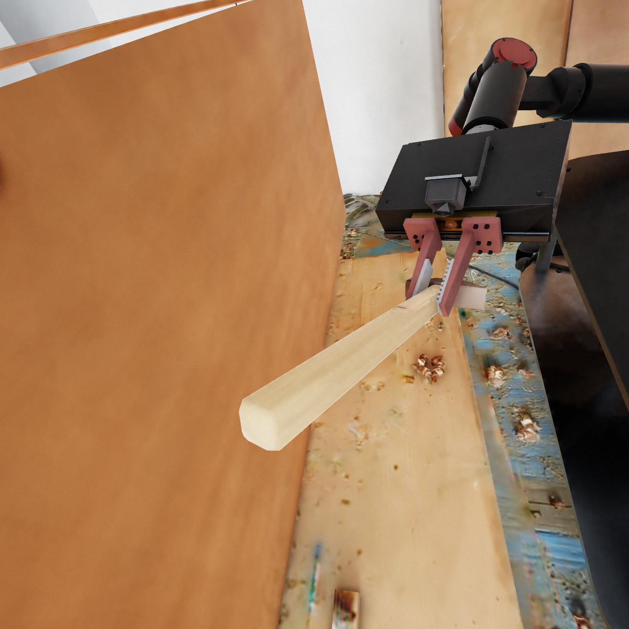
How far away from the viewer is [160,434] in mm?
193

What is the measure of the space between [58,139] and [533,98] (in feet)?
1.53

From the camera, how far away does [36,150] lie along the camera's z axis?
0.451 ft

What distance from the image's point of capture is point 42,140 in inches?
5.52

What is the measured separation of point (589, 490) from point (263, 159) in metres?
0.48

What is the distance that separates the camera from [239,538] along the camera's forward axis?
0.27 metres

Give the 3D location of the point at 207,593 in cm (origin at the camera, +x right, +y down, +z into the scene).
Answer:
(-7.0, 18.4, 22.4)

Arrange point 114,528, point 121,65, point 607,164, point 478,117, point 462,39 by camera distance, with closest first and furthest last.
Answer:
point 114,528, point 121,65, point 478,117, point 607,164, point 462,39

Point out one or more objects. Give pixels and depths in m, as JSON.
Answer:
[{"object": "hammer", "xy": [346, 365], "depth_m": 0.158}, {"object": "wooden trim strip", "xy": [86, 35], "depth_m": 0.178}, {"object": "small block", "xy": [346, 622], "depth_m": 0.299}]

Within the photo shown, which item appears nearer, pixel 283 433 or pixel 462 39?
pixel 283 433

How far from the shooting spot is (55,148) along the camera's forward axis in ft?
0.48

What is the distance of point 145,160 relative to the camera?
0.641ft

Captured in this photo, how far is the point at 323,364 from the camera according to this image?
0.15 meters

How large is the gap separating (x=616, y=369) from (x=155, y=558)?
1.105 feet

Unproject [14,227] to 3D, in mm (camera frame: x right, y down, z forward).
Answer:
(-114, -33, 128)

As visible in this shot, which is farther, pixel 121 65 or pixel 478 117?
pixel 478 117

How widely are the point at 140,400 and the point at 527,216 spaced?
289 millimetres

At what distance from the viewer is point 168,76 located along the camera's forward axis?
0.22 m
